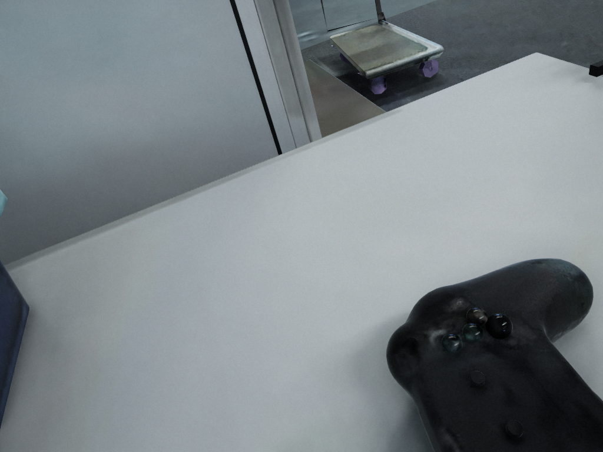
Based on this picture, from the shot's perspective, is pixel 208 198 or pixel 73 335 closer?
pixel 73 335

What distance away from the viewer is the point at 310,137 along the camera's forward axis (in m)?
0.56

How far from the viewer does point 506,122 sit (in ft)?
1.37

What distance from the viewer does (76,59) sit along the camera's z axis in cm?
42.8

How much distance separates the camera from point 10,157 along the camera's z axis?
0.45 metres

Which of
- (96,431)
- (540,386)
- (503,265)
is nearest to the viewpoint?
(540,386)

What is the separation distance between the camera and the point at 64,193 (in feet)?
1.61

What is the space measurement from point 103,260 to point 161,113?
0.534 feet

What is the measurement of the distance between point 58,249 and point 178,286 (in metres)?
0.16

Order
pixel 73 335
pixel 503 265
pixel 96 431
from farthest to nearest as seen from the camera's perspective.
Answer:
pixel 73 335
pixel 503 265
pixel 96 431

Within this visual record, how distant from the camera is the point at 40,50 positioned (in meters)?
0.41

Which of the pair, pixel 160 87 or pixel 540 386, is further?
pixel 160 87

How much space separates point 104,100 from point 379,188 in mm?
272

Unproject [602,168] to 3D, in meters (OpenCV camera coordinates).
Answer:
(0.211, -0.040, 0.338)

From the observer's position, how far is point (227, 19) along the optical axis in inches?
17.88

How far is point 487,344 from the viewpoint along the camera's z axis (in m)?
0.20

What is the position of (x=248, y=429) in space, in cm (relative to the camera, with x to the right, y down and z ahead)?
(-2.7, 10.4, 24.7)

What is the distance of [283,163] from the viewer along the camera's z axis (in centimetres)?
45.6

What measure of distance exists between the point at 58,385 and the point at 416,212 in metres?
0.27

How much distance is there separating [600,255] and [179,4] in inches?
15.25

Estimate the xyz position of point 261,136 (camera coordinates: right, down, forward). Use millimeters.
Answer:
(-44, -99, 533)

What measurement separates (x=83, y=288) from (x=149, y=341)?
3.89 inches
